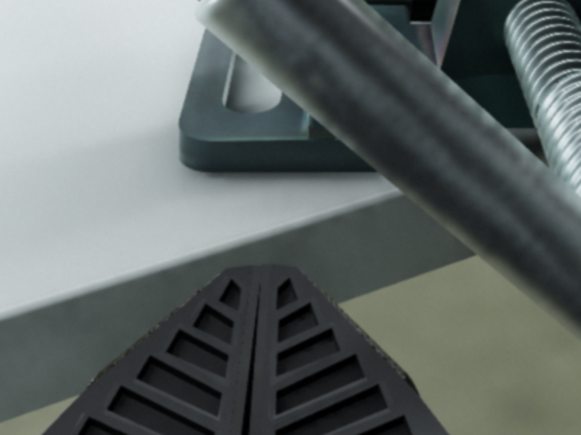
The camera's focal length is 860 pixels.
Input: Relative to the camera, is the surface at (135, 54) farther off than the surface at (512, 88)?
Output: yes
Input: Work out which of the surface at (233, 11) and the surface at (48, 11) is closer to the camera.
Output: surface at (233, 11)
Input: how far away is the surface at (512, 88) from the surface at (287, 324)
I need it in inches. Just the number.
Output: 3.3
